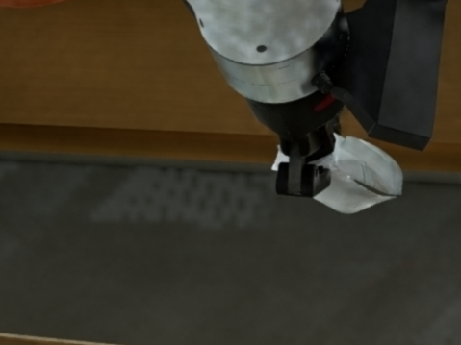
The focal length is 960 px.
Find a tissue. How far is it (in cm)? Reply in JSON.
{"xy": [381, 174], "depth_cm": 76.1}
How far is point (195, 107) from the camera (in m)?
0.886
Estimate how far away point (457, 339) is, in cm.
91.9
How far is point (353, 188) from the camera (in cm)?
74.8
